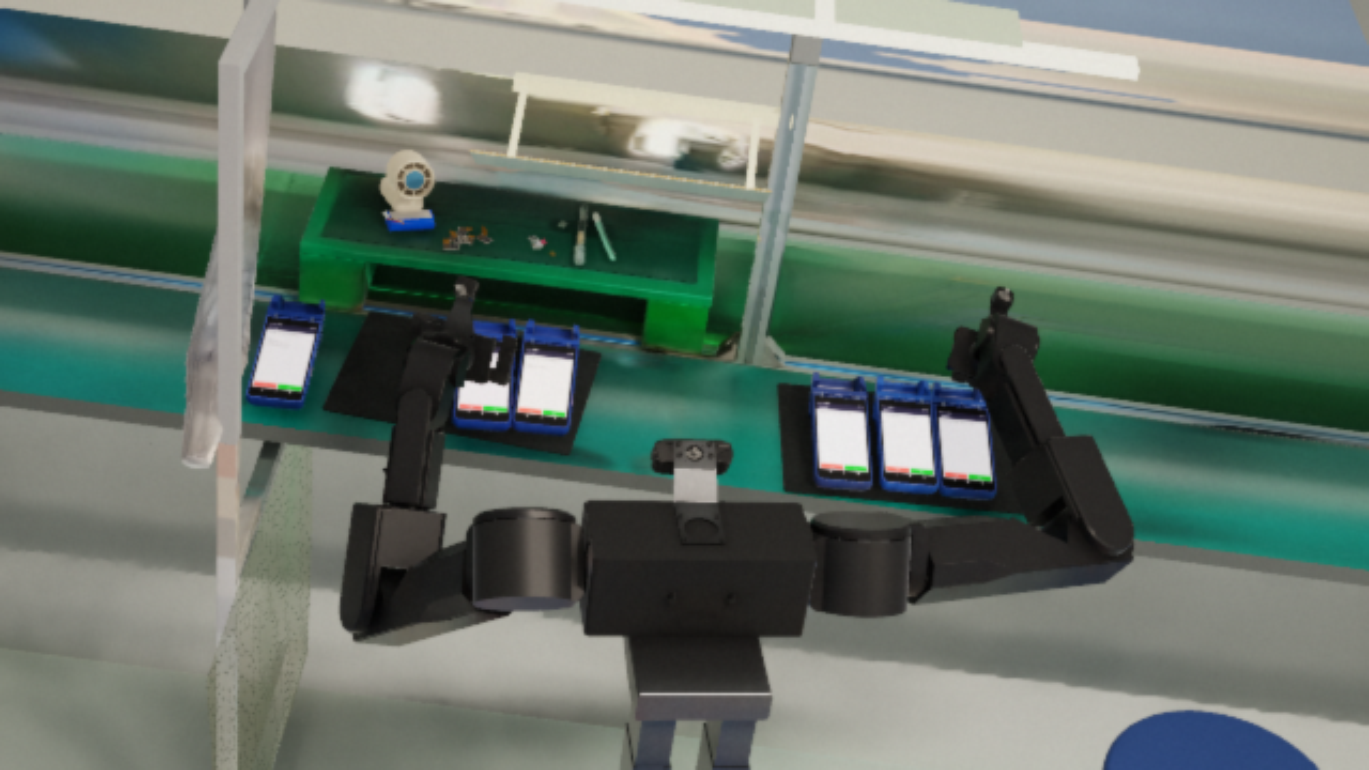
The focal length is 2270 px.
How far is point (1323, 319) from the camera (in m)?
3.686
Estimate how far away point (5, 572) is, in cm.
384.9
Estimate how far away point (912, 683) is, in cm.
389.4
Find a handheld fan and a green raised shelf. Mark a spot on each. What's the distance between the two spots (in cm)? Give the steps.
Handheld fan: pixel (401, 178), depth ≈ 331.1 cm
Green raised shelf: pixel (677, 311), depth ≈ 333.5 cm
Difference across the image ≈ 44.6 cm
Depth difference = 333.5 - 331.1 = 2.4 cm
Distance = √(difference across the image² + depth difference²) = √(44.6² + 2.4²) = 44.7 cm
